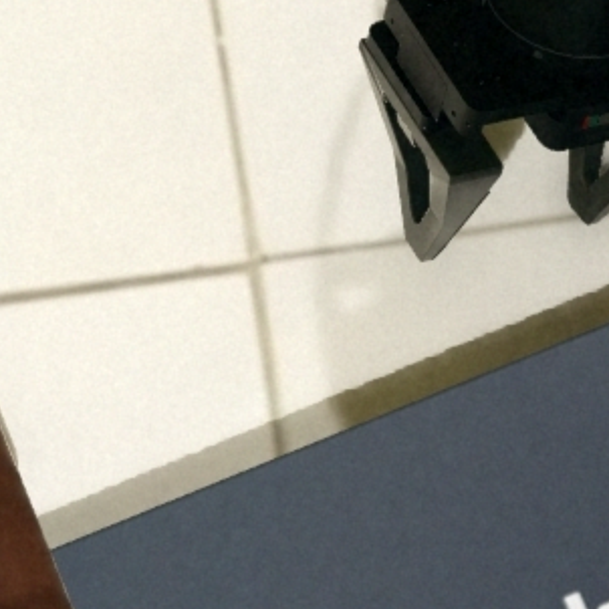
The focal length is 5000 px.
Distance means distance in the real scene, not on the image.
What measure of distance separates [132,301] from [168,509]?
0.498 ft

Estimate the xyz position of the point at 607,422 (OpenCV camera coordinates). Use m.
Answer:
(0.098, 0.038, 1.612)

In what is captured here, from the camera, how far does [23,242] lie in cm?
175.2

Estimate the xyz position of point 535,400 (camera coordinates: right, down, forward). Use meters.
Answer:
(0.075, 0.031, 1.615)

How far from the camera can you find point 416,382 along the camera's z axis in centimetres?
173.4

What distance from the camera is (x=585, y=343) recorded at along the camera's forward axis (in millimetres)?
1619

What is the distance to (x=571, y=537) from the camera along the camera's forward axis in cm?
160.3

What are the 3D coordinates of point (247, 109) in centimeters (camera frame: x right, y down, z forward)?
(-2.0, -6.9, 176.1)

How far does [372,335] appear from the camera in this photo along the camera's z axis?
173.9 centimetres

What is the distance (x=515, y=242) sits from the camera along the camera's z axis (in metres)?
1.745

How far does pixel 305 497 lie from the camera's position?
1609mm

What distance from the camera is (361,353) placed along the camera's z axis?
1.737 m

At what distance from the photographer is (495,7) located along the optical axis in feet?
5.343
